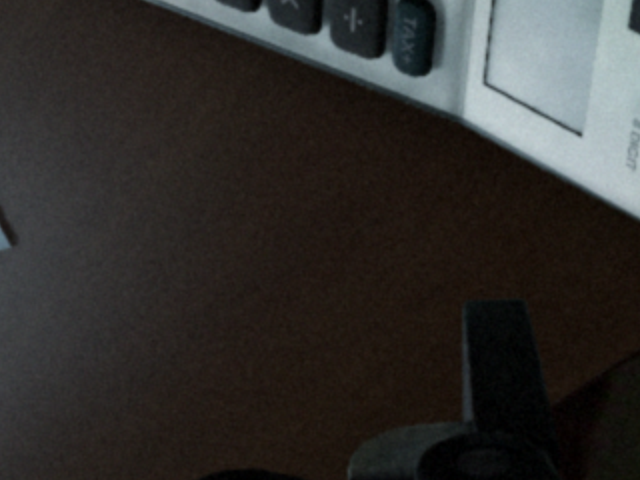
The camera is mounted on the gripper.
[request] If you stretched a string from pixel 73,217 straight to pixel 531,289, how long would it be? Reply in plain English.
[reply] About 12.6 cm.
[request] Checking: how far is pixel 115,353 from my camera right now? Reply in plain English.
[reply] About 37.9 cm.
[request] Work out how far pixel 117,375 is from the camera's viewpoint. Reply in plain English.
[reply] 38.3 cm.
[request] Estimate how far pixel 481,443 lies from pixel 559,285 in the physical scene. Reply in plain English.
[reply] ~16.2 cm
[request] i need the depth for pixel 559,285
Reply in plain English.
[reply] Around 28.5 cm.
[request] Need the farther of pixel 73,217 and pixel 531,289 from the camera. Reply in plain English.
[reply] Pixel 73,217, it's more distant.
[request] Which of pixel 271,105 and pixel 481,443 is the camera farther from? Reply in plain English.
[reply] Pixel 271,105 is further away.
